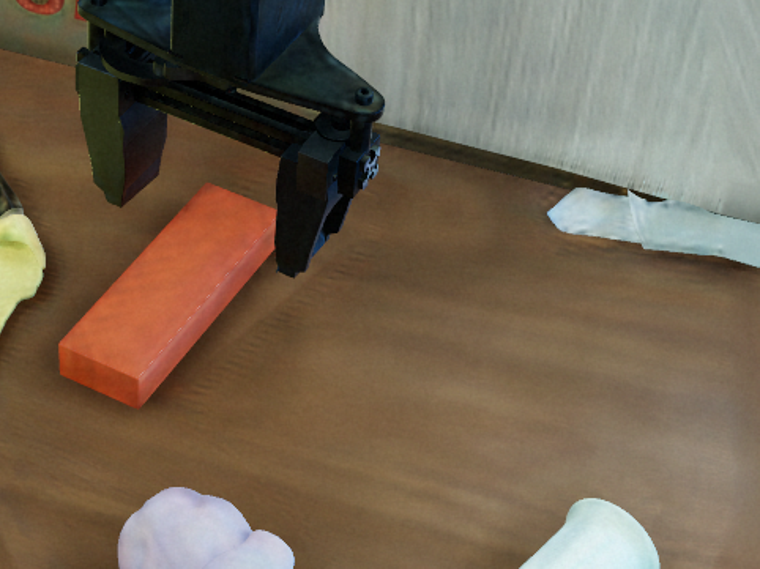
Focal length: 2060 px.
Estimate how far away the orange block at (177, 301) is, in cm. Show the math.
Actual span ≈ 3.1 cm
Opposite edges: (132, 262), (207, 326)
Span in pixels = √((207 − 132)² + (326 − 262)²) = 99 px
Distance from the camera = focal length × actual span ÷ span in pixels = 2060 × 3.1 ÷ 99 = 64.5 cm
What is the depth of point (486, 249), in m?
0.668
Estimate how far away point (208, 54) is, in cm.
58.9
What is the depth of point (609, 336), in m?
0.640
